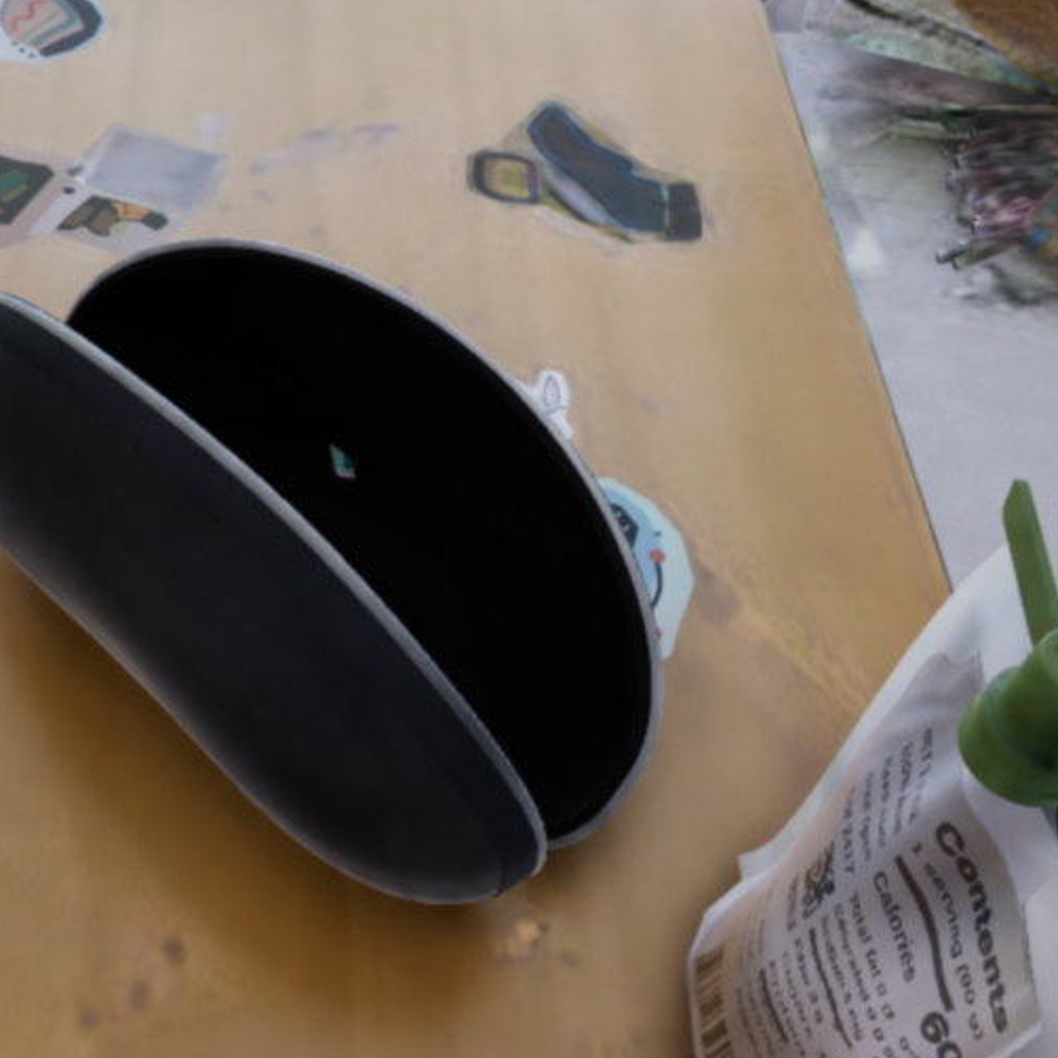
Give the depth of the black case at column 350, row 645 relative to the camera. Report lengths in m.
The black case at column 350, row 645 sits about 0.239 metres away.

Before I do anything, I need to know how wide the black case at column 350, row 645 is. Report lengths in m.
Best guess: 0.092 metres.

